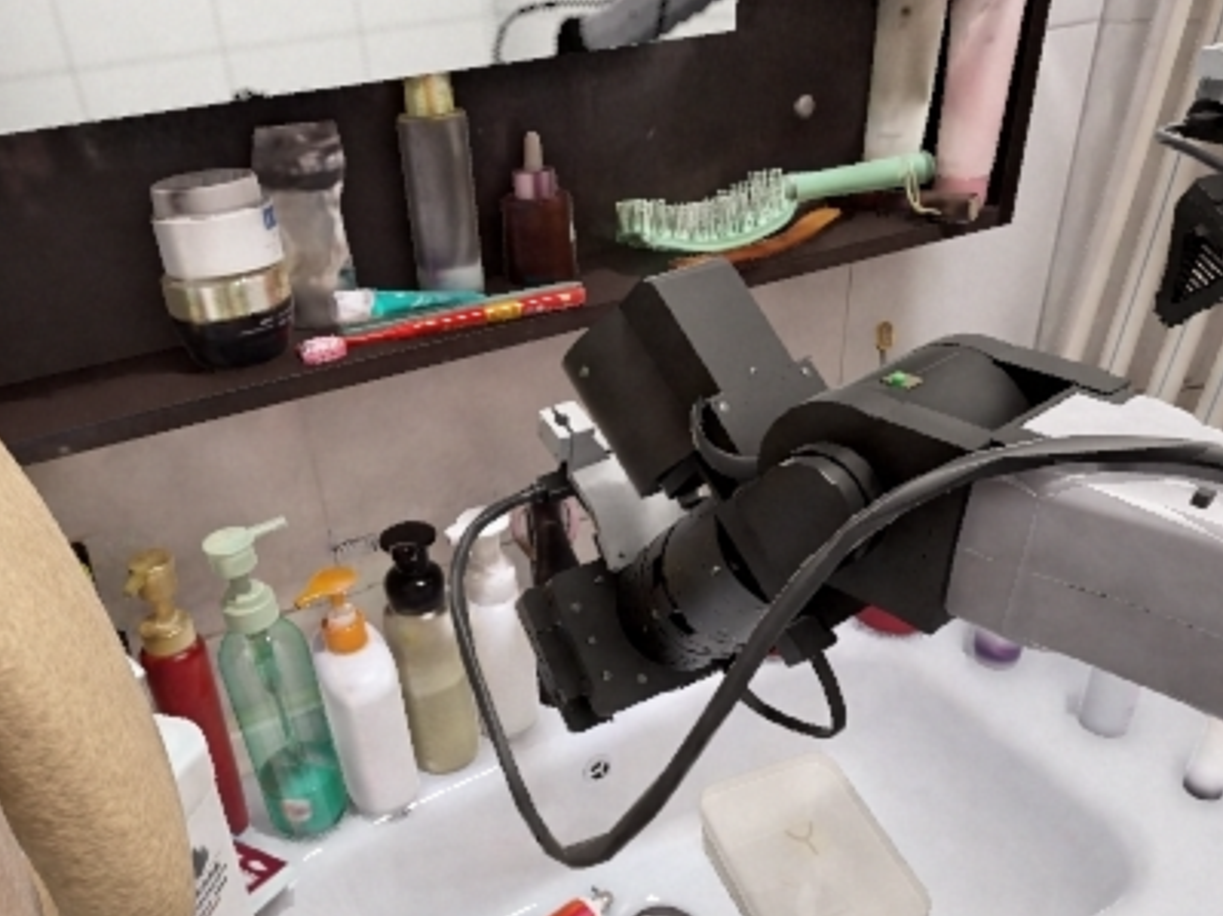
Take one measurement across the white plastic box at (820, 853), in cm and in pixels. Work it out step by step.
True size: about 13.2 cm
Edges: (736, 904), (876, 820)
Size in pixels = sqrt((876 - 736)^2 + (904 - 820)^2) = 163 px
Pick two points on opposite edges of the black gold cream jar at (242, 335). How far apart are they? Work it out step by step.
True size: about 6.3 cm
Edges: (184, 344), (290, 328)
Size in pixels = sqrt((290 - 184)^2 + (344 - 328)^2) = 107 px
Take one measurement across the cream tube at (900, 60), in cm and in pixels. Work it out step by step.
True size: about 4.6 cm
Edges: (873, 58), (937, 63)
Size in pixels = sqrt((937 - 873)^2 + (63 - 58)^2) = 64 px
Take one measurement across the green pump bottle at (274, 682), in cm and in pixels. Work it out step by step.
True size: about 6.0 cm
Edges: (226, 693), (315, 673)
Size in pixels = sqrt((315 - 226)^2 + (693 - 673)^2) = 91 px
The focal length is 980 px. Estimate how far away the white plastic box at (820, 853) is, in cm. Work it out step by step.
Distance from the camera = focal length * true size / size in pixels = 980 * 13.2 / 163 = 79.4 cm
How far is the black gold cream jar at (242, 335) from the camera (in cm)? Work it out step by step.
Distance from the camera = focal length * true size / size in pixels = 980 * 6.3 / 107 = 57.7 cm
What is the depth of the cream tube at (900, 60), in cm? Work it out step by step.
Distance from the camera = focal length * true size / size in pixels = 980 * 4.6 / 64 = 70.4 cm
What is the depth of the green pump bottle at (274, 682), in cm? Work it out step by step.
Distance from the camera = focal length * true size / size in pixels = 980 * 6.0 / 91 = 64.6 cm
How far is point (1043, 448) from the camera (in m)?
0.229
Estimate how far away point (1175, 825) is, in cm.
67.3
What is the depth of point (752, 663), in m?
0.239
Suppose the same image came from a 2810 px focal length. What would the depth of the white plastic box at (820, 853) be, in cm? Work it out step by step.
Distance from the camera = focal length * true size / size in pixels = 2810 * 13.2 / 163 = 227.6 cm
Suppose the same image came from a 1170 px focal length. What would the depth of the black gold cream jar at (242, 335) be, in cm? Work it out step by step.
Distance from the camera = focal length * true size / size in pixels = 1170 * 6.3 / 107 = 68.9 cm
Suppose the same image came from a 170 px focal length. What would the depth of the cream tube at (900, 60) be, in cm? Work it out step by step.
Distance from the camera = focal length * true size / size in pixels = 170 * 4.6 / 64 = 12.2 cm
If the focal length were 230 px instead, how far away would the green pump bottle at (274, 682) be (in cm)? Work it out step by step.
Distance from the camera = focal length * true size / size in pixels = 230 * 6.0 / 91 = 15.2 cm
